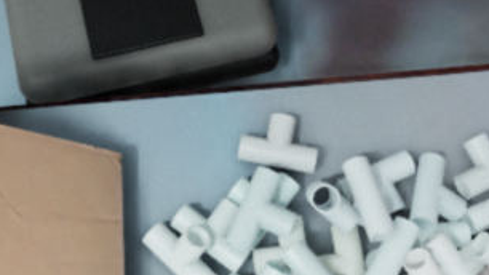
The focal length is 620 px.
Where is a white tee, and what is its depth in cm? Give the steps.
Location: (259, 151)
Edge pixels: (275, 165), (285, 115)
Apparent span = sqrt((285 - 275)^2 + (165 - 115)^2) = 51 px
Physical span: about 4.9 cm
Distance = focal length * physical span / apparent span = 620 * 4.9 / 51 = 59.6 cm
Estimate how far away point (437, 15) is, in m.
1.349
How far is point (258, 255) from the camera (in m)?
0.540
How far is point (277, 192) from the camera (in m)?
0.557
